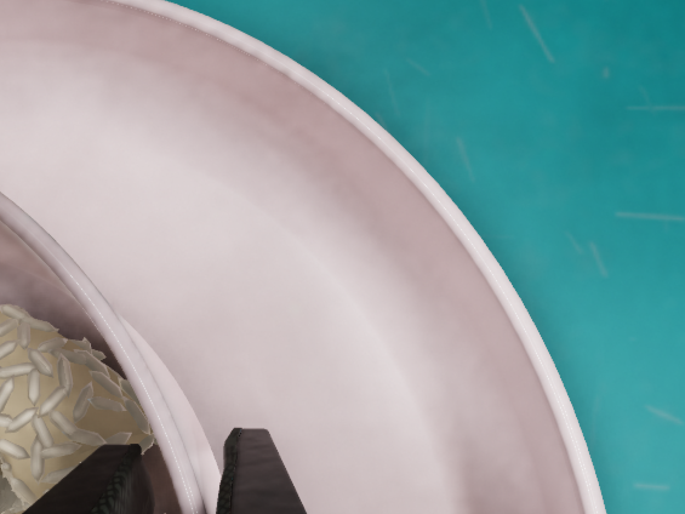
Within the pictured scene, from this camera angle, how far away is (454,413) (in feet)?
0.41

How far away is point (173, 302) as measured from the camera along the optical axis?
0.443 ft

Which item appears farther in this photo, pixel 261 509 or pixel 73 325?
pixel 73 325

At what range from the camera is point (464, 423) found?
125mm

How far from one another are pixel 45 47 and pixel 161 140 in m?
0.02

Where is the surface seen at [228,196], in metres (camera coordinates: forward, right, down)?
(0.137, -0.018, -0.009)

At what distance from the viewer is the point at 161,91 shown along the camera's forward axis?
0.14m

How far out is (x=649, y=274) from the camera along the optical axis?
130 millimetres

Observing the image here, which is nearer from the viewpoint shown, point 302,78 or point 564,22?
point 302,78

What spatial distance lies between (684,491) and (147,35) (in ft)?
0.33

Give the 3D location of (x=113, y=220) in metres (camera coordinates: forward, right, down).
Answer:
(0.138, -0.037, -0.006)

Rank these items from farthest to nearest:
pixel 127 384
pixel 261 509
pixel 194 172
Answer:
pixel 194 172 → pixel 127 384 → pixel 261 509

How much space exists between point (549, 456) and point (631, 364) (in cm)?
2.6

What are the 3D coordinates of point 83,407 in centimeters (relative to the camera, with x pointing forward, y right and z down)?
(11.1, -3.3, 1.9)

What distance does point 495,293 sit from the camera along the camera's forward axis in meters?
0.11

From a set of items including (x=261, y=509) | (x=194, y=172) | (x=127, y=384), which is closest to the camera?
(x=261, y=509)

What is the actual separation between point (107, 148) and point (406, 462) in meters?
0.07

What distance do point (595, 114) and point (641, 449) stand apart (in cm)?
5.0

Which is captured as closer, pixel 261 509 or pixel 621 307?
pixel 261 509

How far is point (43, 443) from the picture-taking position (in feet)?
0.36

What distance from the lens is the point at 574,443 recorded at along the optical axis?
10.4cm

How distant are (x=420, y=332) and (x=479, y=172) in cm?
2.7

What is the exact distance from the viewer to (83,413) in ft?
0.36
